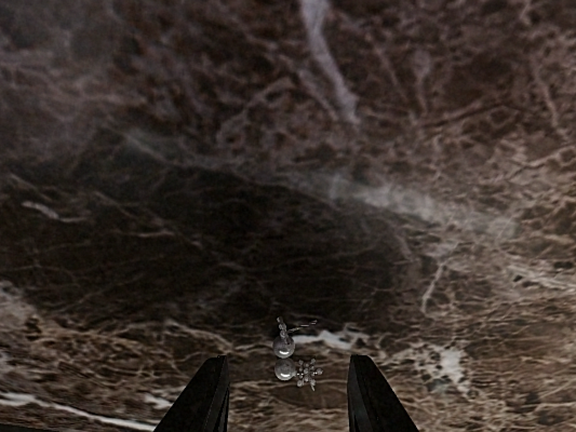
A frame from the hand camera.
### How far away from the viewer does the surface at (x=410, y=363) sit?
118 mm

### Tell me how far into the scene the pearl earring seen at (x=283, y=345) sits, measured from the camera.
106 mm

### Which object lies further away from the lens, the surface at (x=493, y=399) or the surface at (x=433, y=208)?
the surface at (x=493, y=399)

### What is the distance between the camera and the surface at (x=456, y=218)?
87 mm

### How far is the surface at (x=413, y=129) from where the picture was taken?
76 mm

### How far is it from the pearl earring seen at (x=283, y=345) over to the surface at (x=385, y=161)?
64 mm

